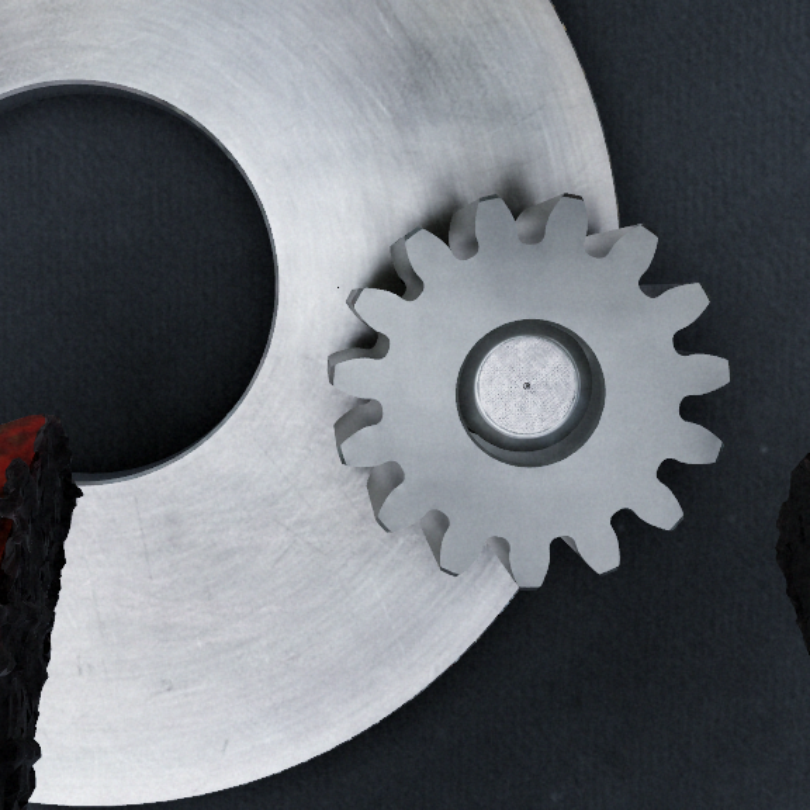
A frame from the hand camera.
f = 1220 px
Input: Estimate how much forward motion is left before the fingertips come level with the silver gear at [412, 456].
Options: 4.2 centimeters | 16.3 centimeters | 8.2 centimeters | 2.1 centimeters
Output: 2.1 centimeters
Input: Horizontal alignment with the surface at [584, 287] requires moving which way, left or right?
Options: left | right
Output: right
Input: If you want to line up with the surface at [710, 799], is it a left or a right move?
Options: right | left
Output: right
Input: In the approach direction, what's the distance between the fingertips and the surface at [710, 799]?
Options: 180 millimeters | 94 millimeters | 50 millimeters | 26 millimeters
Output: 26 millimeters
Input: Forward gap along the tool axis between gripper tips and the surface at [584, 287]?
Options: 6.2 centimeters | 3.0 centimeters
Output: 3.0 centimeters
